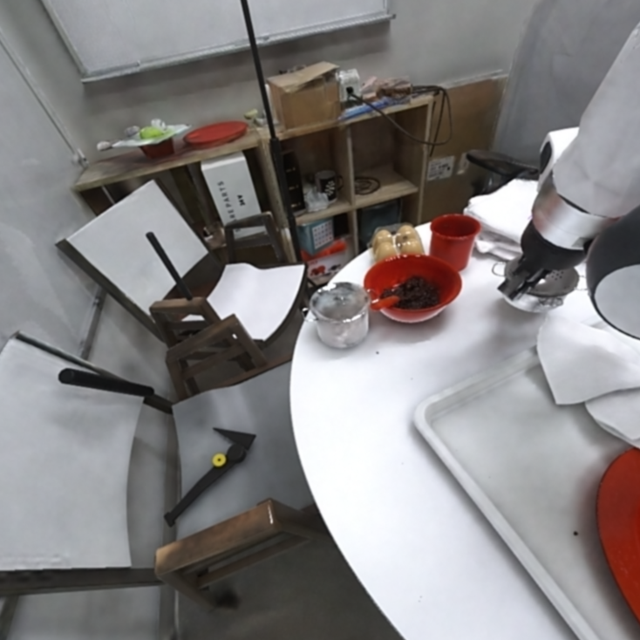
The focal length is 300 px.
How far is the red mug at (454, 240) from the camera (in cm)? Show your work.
Real size ≈ 8.7 cm
Opposite edges: (431, 232), (473, 247)
Size in pixels = √((473 − 431)² + (247 − 232)²) = 45 px
Depth = focal length × real size / size in pixels = 300 × 8.7 / 45 = 58.0 cm
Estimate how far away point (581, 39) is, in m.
0.99
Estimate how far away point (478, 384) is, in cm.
40.6
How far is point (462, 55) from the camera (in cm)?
139.2
